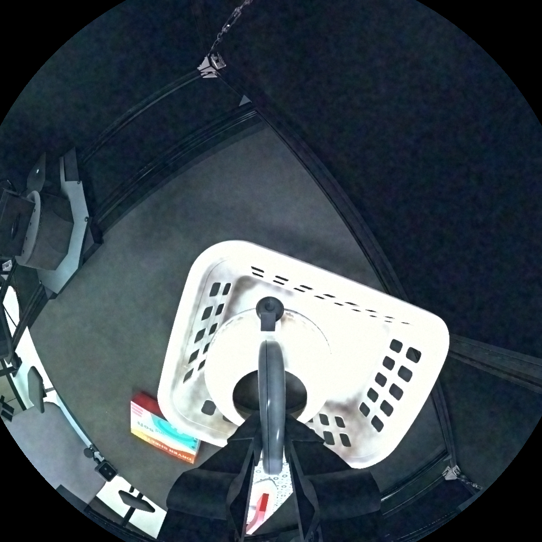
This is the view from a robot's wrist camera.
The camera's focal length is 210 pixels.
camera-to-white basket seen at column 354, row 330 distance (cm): 26.7
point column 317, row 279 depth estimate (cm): 16.1
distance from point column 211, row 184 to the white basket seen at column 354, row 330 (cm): 28.6
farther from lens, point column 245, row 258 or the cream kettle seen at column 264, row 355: point column 245, row 258
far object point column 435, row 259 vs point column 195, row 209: point column 195, row 209
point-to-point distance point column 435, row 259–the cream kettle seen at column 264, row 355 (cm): 19.6
